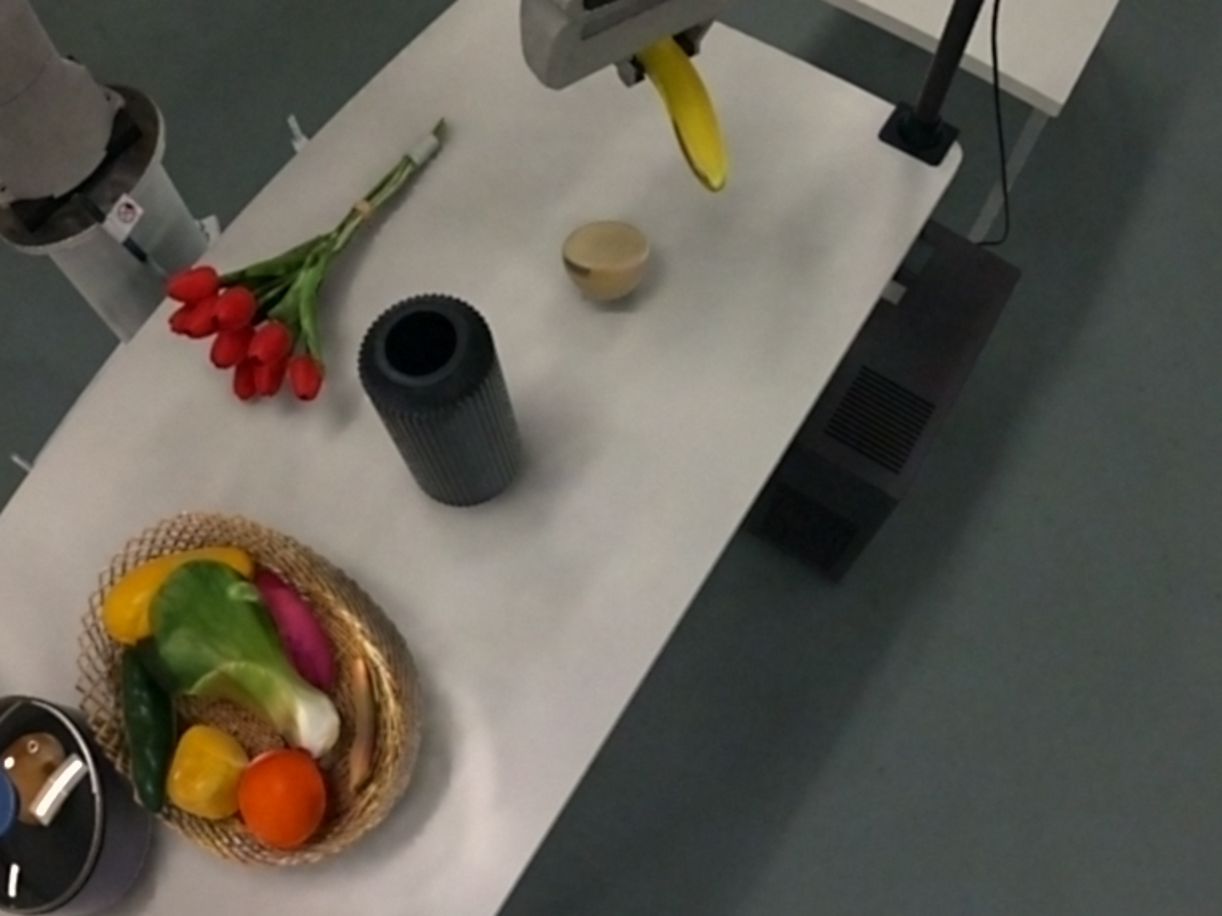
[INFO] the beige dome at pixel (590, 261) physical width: 7.6 centimetres.
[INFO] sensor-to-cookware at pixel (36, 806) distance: 55.4 centimetres.
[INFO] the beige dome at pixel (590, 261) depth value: 82.2 centimetres.
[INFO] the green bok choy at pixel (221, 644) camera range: 64.4 centimetres.
